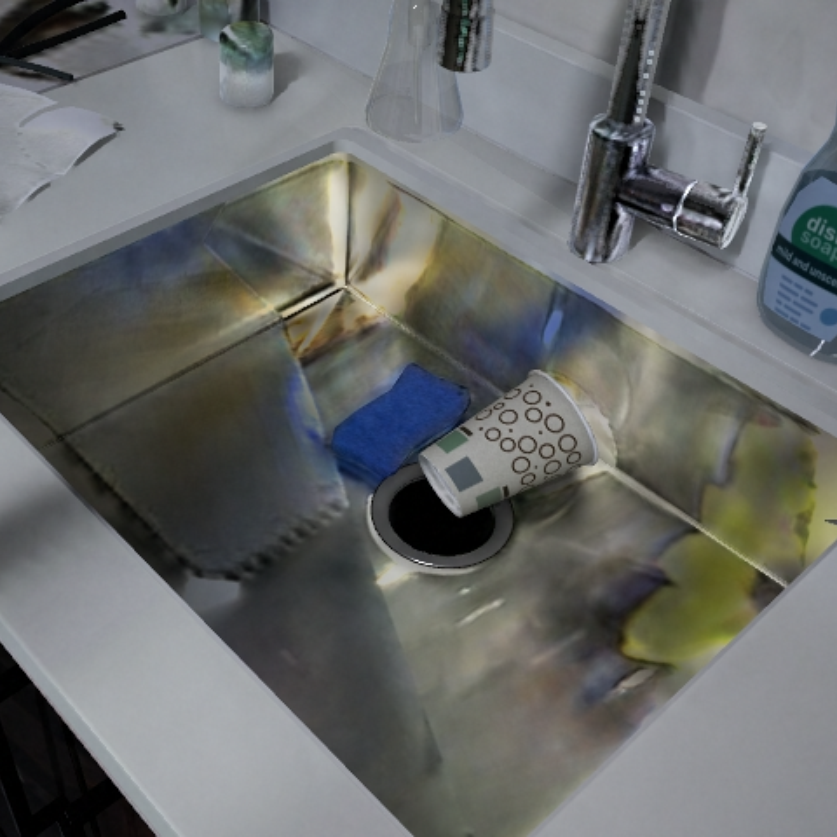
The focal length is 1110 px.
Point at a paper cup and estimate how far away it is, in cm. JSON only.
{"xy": [489, 461], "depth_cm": 88.8}
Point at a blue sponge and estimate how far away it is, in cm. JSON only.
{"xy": [431, 410], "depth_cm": 99.6}
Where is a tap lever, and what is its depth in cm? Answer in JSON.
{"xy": [696, 220], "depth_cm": 78.4}
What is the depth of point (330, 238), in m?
1.097
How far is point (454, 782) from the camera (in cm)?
75.0
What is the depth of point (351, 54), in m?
1.084
